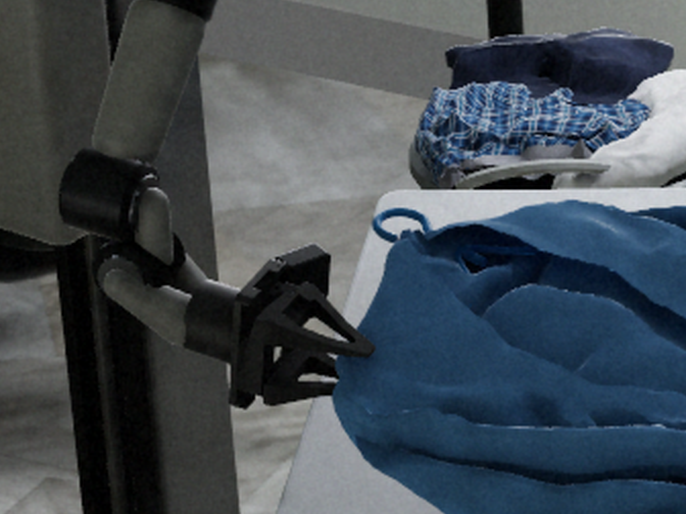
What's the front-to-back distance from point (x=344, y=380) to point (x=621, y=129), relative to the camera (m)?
~1.12 m
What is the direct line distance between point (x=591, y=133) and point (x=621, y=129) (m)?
~0.04 m
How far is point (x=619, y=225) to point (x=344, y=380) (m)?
~0.31 m
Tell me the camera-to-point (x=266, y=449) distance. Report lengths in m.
~5.91 m
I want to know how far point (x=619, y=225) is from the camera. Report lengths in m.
~4.22 m
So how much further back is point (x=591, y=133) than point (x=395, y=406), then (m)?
~1.11 m
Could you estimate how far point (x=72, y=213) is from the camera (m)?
~4.05 m
